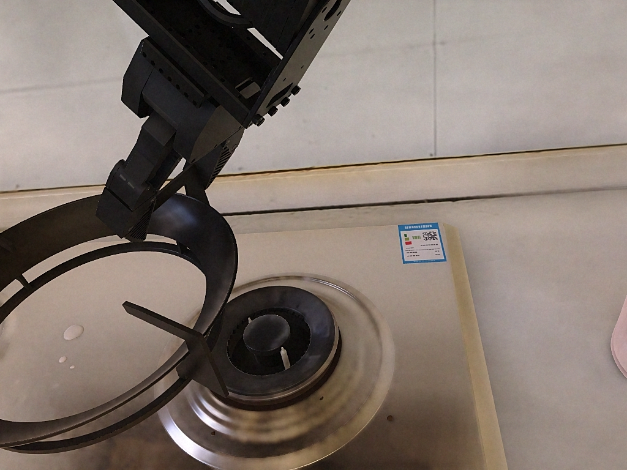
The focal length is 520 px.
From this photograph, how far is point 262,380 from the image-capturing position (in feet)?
1.426

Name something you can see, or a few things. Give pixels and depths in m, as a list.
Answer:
- black pot support (204, 225): 0.428 m
- burner ring (300, 307): 0.494 m

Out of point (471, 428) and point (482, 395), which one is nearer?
point (471, 428)

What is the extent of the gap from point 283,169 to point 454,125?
0.216 m

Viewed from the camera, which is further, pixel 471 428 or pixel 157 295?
pixel 157 295

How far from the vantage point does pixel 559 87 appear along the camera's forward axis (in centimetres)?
56.9

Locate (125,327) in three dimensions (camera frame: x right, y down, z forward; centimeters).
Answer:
(-19.7, 9.7, 54.3)

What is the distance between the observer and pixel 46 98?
628mm

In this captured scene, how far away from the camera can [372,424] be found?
1.376ft

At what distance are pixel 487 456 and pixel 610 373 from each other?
138mm

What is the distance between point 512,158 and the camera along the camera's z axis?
0.610 metres

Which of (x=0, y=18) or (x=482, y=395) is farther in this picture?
(x=0, y=18)

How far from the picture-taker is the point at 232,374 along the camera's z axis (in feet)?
1.456

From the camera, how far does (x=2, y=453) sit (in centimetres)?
44.7

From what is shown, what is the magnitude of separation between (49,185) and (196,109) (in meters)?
0.526

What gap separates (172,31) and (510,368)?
381 millimetres

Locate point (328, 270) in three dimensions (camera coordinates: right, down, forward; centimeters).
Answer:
(1.6, 3.9, 56.7)

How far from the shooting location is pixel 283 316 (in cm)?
51.0
